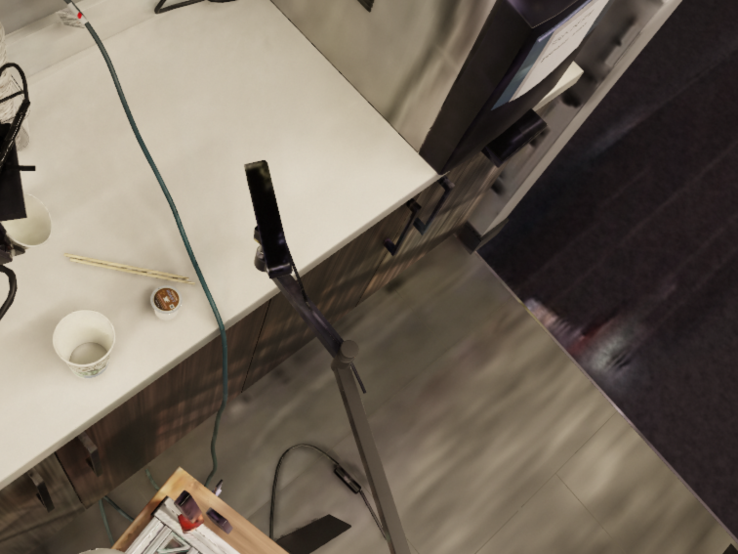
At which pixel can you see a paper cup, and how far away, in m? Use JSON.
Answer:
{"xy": [97, 333], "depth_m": 1.288}

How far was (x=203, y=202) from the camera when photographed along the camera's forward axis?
57.90 inches

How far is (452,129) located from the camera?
1.492 metres

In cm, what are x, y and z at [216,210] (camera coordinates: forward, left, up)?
(147.0, 27.3, 11.9)

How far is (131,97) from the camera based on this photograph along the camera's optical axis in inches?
60.02

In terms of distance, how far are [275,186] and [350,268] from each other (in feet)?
1.255

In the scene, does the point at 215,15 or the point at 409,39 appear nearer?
the point at 409,39

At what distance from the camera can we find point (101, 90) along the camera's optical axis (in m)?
1.516

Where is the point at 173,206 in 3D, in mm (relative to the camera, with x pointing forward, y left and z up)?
(1359, 324, 116)

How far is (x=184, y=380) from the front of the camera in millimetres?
1595

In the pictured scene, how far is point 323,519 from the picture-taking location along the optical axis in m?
2.110

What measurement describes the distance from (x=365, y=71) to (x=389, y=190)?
235 mm

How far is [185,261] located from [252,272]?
0.115m

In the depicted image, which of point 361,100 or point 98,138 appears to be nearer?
point 98,138

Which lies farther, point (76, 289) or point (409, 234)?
point (409, 234)

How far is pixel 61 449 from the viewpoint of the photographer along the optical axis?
1.381 meters

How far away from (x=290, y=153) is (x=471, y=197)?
772 mm

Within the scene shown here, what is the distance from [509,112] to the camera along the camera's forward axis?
1516mm
